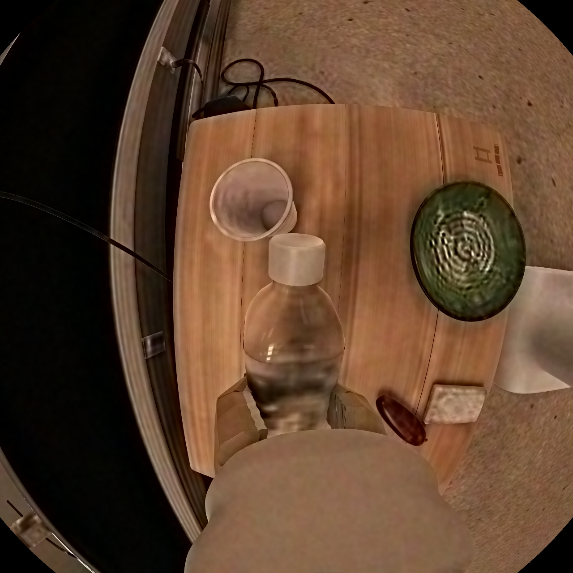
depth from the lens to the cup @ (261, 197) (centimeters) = 35.7
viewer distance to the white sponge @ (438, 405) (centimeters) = 32.8
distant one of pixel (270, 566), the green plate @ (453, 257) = green plate @ (453, 257)
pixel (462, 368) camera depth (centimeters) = 33.6
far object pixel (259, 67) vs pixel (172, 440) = pixel (259, 67)
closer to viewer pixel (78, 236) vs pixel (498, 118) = pixel (78, 236)
